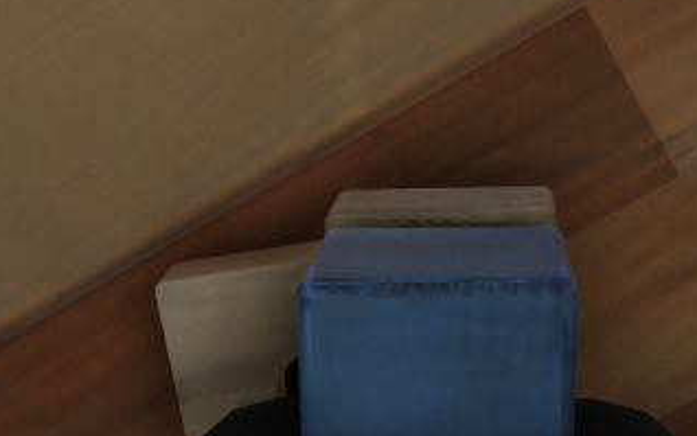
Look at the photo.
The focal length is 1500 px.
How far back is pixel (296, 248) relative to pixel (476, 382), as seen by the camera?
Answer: 5.9 centimeters
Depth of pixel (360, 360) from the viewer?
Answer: 15.4 centimeters
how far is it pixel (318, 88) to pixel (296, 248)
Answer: 2.3 centimeters
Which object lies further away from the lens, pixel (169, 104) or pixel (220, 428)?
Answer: pixel (169, 104)
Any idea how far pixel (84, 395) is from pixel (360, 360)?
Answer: 8.2 centimeters
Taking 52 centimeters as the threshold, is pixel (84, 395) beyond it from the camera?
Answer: no
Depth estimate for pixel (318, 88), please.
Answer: 21.2 centimeters
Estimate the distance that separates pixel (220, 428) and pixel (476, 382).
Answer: 3.1 centimeters
